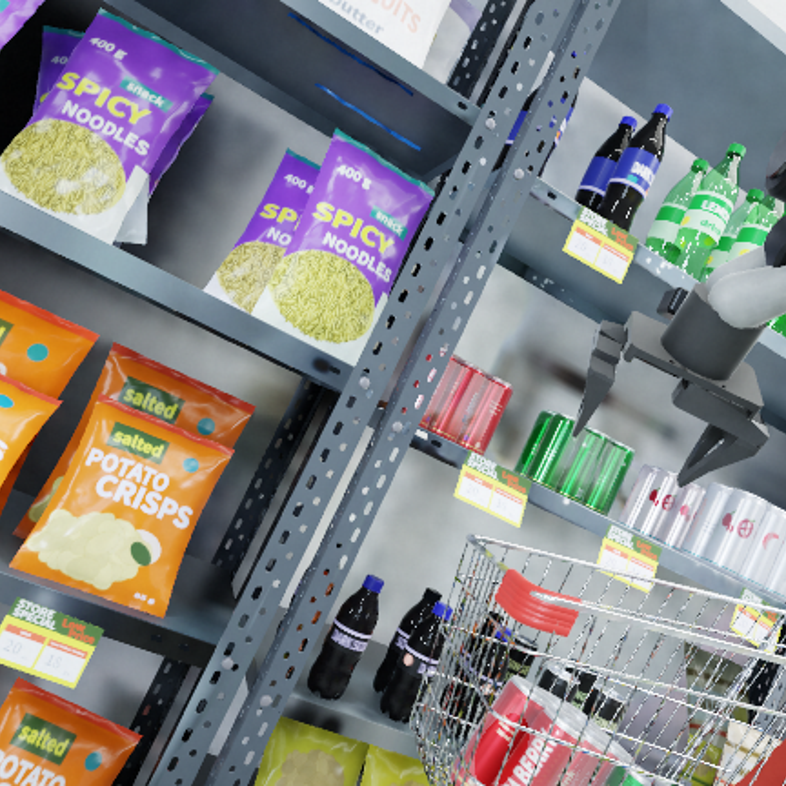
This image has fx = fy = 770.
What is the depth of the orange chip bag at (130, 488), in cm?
94.7
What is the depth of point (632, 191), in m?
1.152
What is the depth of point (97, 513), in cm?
93.3
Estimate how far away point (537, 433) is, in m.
1.397
